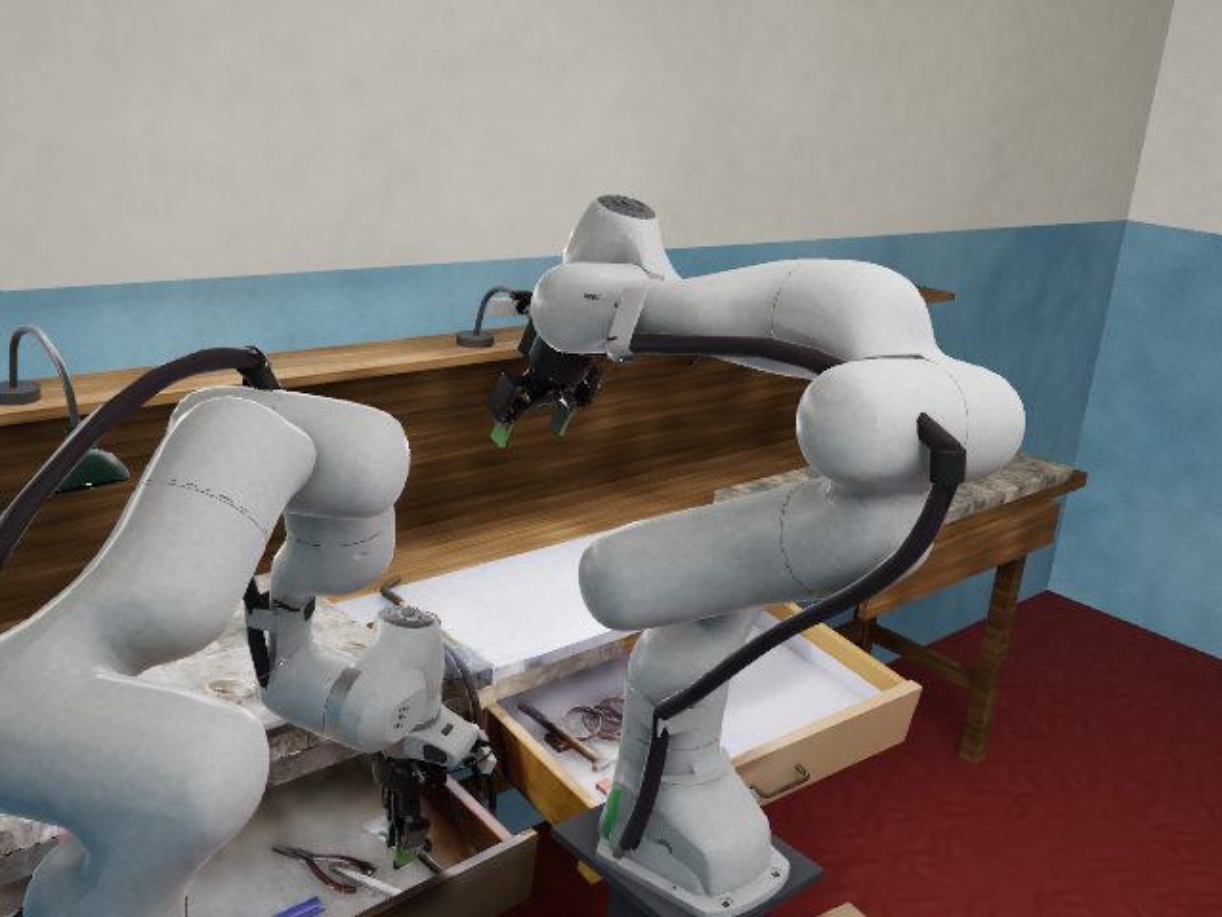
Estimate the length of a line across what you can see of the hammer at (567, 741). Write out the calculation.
Physical size ≈ 16.1 cm
Edge pixels: (519, 710), (608, 767)
Size in the image = √((608 - 519)² + (767 - 710)²) = 106 px
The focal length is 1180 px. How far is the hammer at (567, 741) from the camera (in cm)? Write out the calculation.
Depth = focal length × physical size / size in the image = 1180 × 16.1 / 106 = 179.2 cm
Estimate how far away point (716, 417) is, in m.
2.751
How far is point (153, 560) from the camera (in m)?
0.864
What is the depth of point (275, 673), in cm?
132.7
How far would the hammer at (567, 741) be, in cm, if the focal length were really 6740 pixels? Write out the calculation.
Depth = focal length × physical size / size in the image = 6740 × 16.1 / 106 = 1023.7 cm
